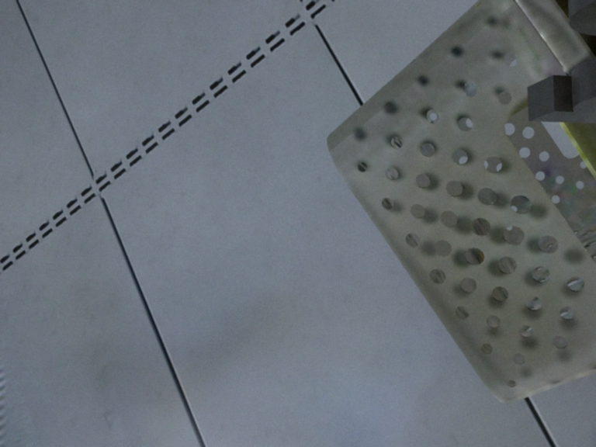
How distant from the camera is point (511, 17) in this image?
237mm

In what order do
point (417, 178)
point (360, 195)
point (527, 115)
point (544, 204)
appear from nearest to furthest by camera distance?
point (544, 204), point (360, 195), point (417, 178), point (527, 115)

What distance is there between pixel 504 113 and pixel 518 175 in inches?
0.87

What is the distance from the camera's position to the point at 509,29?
0.237m

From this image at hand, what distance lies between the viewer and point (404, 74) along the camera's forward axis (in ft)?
0.863

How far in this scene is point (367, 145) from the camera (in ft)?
0.862

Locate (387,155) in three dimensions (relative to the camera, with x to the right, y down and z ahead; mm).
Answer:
(33, -25, 260)

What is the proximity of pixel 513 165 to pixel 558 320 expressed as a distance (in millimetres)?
59

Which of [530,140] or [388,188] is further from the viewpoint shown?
[530,140]

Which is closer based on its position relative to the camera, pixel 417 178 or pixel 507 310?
pixel 507 310

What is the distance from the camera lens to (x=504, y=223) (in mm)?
252

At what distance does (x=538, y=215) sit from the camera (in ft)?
0.810

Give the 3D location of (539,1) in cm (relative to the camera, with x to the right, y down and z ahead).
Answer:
(7.6, -7.0, 22.3)

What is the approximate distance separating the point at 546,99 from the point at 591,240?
1.203 feet

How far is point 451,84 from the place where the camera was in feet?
0.809

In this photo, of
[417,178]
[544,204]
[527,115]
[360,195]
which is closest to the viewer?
[544,204]

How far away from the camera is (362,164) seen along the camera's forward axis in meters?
0.293

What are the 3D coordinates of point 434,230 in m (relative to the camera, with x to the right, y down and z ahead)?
(0.051, 0.002, 0.262)

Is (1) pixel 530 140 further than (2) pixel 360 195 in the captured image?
Yes

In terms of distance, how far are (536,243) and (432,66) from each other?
0.073 m

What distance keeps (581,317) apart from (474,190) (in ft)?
0.194

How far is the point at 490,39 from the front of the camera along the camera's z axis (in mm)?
241

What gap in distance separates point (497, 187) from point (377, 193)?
4.4cm
